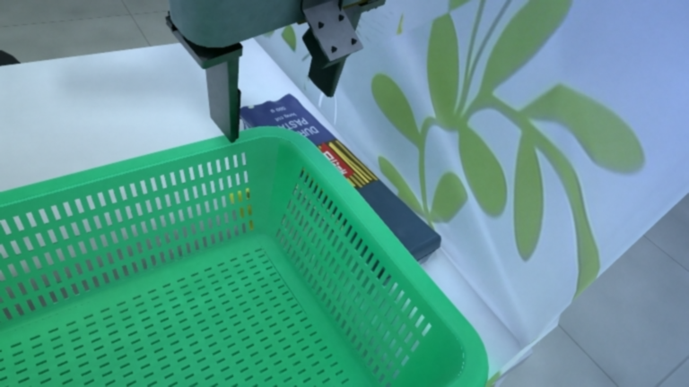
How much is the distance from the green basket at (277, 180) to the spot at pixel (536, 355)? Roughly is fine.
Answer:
111 cm
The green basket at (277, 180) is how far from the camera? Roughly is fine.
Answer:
41 cm
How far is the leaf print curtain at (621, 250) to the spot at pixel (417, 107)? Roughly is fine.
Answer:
22 cm
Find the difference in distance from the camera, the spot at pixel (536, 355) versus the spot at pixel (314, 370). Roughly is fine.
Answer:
89 cm
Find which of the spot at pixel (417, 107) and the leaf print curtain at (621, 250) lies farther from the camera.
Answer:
the spot at pixel (417, 107)
